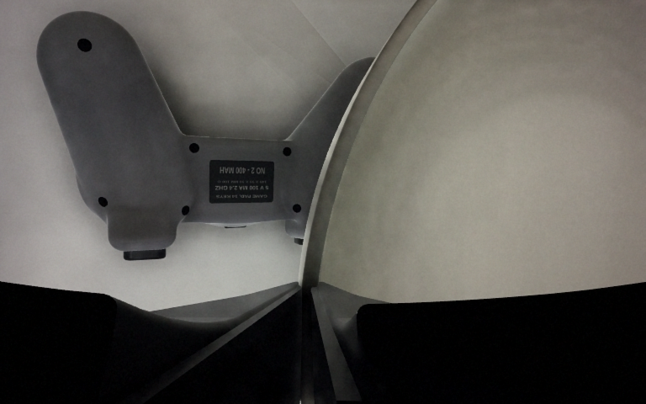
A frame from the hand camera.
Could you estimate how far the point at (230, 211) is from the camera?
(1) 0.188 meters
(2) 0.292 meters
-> 1
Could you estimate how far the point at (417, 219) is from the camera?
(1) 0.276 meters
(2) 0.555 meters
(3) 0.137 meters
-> 3
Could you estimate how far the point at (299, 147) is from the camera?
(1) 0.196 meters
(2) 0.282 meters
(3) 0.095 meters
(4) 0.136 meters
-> 1
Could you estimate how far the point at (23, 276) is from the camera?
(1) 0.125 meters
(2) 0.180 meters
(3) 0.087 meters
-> 2
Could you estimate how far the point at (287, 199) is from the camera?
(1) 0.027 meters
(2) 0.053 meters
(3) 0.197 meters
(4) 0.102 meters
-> 3
